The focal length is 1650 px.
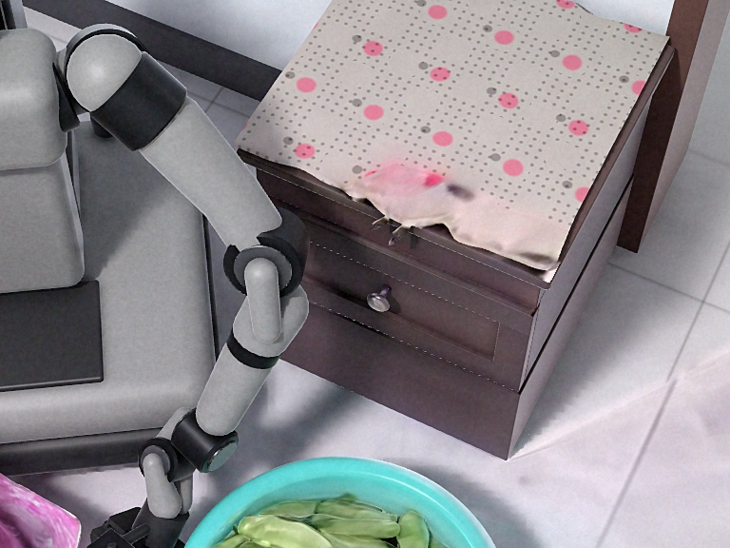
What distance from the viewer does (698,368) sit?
2.292m

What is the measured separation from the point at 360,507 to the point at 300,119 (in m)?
0.483

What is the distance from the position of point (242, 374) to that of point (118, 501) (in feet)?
1.287

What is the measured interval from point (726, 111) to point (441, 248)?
0.826 metres

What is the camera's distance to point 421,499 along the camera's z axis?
1996mm

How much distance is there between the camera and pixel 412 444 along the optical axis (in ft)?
7.269

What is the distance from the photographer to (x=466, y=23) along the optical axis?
6.678 ft

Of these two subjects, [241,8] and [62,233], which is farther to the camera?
[241,8]

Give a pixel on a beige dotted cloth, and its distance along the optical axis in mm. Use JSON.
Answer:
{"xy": [389, 81], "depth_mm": 1981}

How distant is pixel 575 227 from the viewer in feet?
6.149

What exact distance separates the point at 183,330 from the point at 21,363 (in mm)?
204

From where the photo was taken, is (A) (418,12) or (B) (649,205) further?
(B) (649,205)

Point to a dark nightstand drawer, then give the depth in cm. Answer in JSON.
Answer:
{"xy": [499, 346], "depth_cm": 199.1}

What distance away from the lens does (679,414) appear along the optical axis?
2.251 meters

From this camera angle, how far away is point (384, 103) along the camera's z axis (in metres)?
1.962

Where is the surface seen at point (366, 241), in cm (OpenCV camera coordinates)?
(0.2, -3.9, 196.0)

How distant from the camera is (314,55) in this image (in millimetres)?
2000

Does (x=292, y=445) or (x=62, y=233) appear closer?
(x=62, y=233)

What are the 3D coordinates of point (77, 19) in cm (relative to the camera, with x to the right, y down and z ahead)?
(-45.3, -40.1, 259.7)
